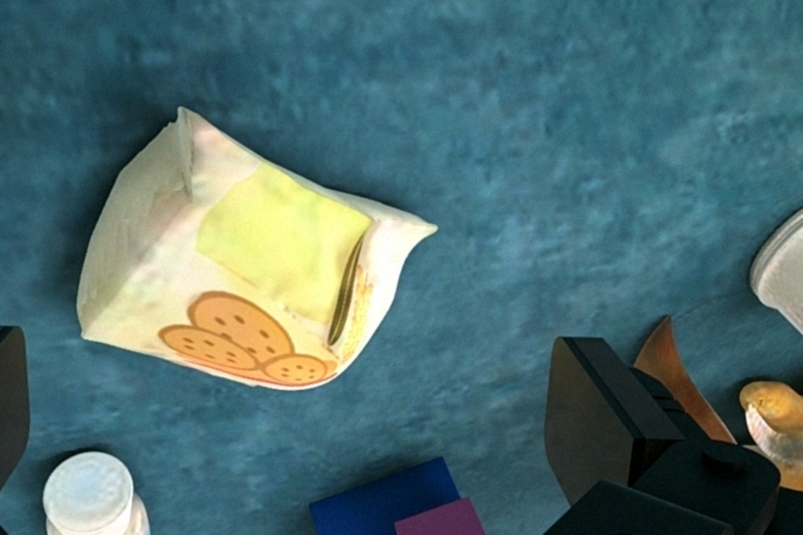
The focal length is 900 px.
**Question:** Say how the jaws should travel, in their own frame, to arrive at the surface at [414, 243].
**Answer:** right 3.6 centimeters, down 1.6 centimeters and forward 13.6 centimeters

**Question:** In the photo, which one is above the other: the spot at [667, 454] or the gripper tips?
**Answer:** the gripper tips

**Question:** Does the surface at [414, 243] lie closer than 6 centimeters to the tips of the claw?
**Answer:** nope

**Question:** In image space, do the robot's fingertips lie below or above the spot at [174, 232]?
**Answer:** below

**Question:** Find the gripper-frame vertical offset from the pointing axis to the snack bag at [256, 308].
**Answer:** down 2.6 centimeters

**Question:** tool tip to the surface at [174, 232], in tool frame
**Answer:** left 3.2 centimeters, up 0.1 centimeters and forward 8.6 centimeters

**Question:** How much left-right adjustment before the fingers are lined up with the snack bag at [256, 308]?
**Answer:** left 1.2 centimeters

